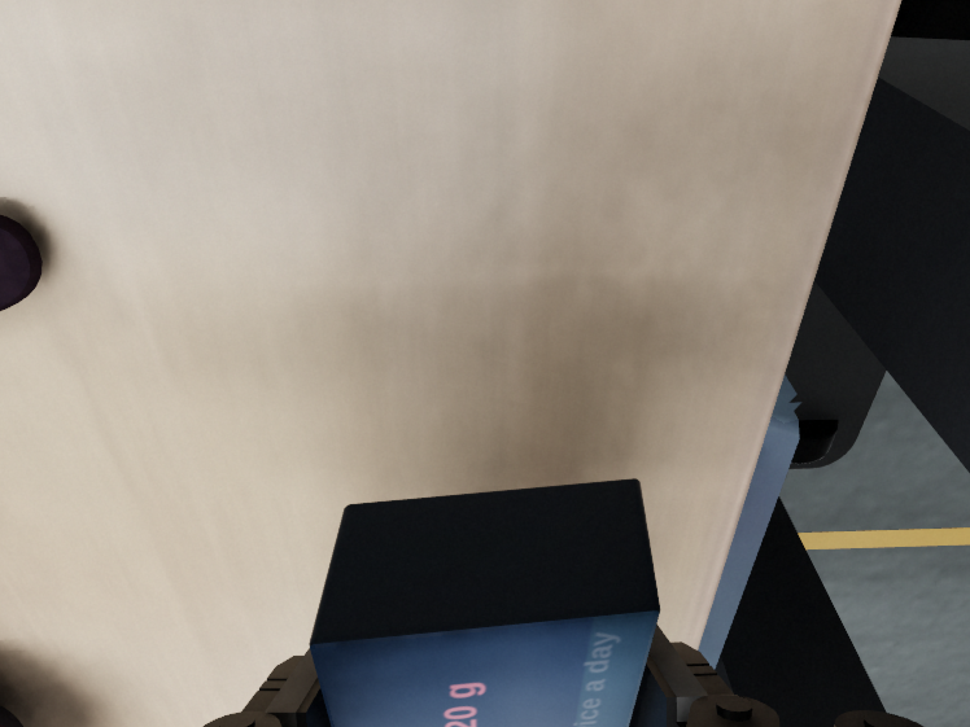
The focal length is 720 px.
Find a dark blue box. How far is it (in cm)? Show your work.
Pixel: (451, 644)
Edges: (320, 689), (646, 659)
Apparent span = √((646 - 320)² + (689 - 659)²) = 327 px
Physical span ≈ 5.2 cm
Distance from the camera = focal length · physical span / apparent span = 720 · 5.2 / 327 = 11.4 cm
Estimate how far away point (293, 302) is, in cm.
14.6
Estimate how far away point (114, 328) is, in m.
0.15
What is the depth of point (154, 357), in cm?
15.4
